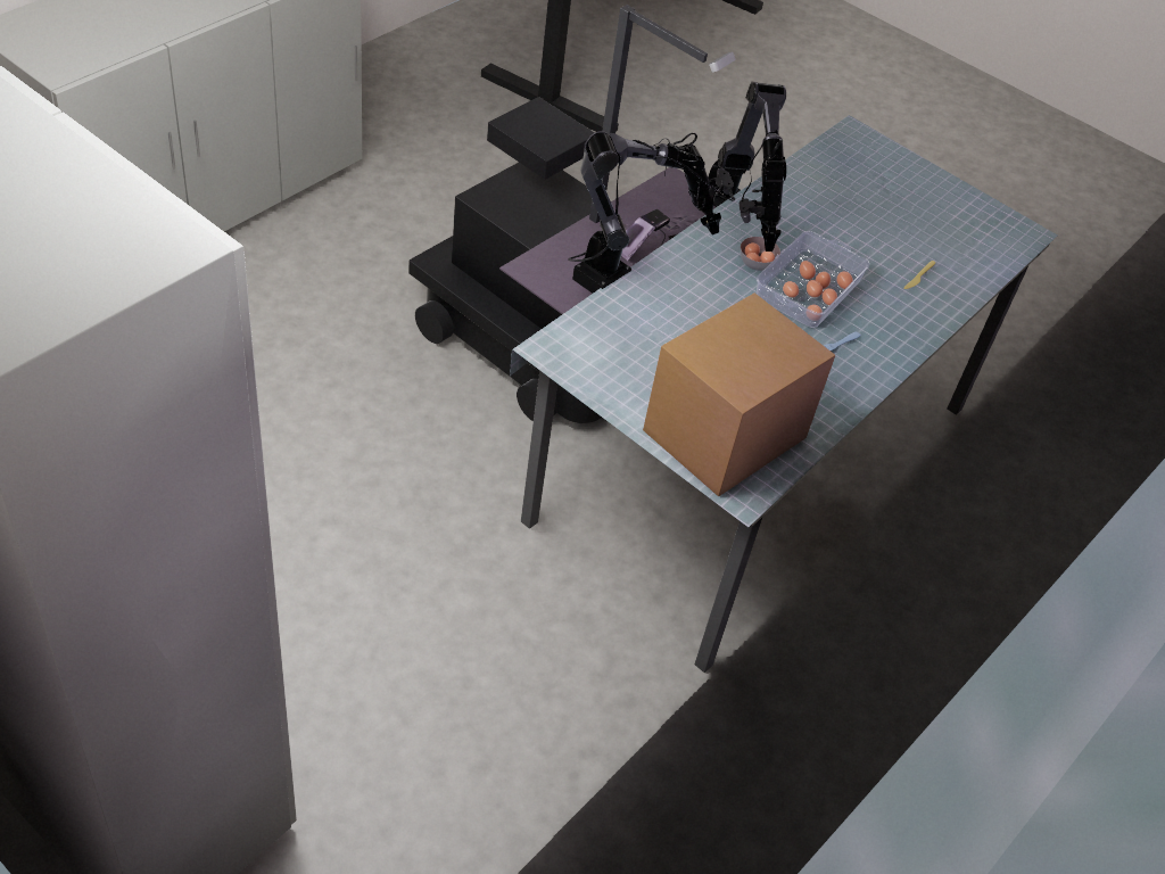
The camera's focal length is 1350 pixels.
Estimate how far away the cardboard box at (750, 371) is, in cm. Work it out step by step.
Real span ≈ 43.9 cm
Edge pixels: (675, 458), (793, 323)
Span in pixels = √((793 - 675)² + (458 - 323)²) = 179 px
Distance from the camera = focal length × real span / span in pixels = 1350 × 43.9 / 179 = 331.1 cm
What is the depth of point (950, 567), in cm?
421.8
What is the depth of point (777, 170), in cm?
372.2
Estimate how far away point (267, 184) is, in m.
4.862
